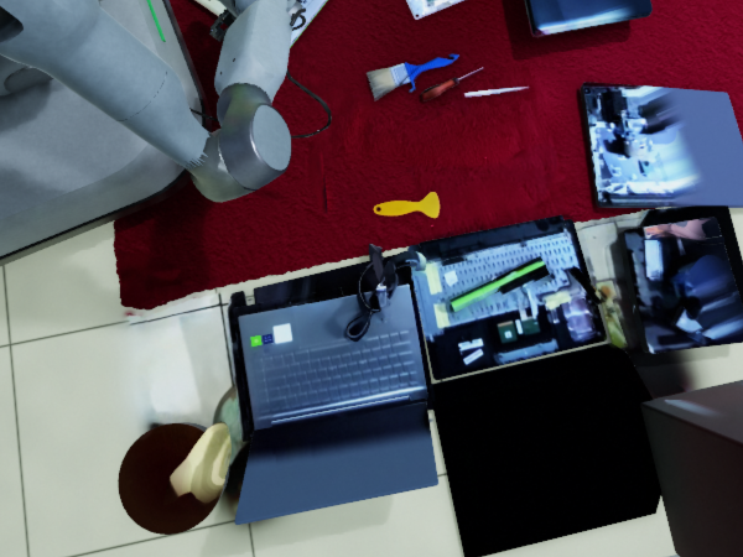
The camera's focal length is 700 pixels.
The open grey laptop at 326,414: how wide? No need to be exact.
1 ft
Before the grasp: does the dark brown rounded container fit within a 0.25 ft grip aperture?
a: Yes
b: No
b
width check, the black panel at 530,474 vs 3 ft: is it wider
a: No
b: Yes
a
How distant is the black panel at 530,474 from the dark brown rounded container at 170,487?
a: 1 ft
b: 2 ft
b
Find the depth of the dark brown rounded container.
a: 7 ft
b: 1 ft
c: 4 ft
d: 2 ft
c
